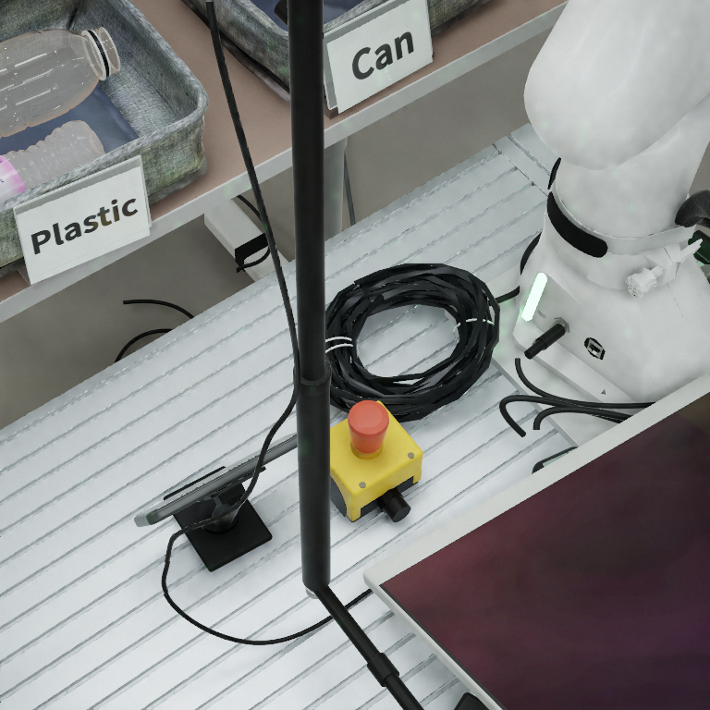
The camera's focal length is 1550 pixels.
In this image, the depth of the emergency stop button located at (365, 436) is roughly 1.3 meters.
The photo places the large clear plastic bottle located at (28, 96) at a depth of 1.3 meters.
A straight line from the large clear plastic bottle located at (28, 96) to the phone located at (167, 504) would be 0.4 meters long.
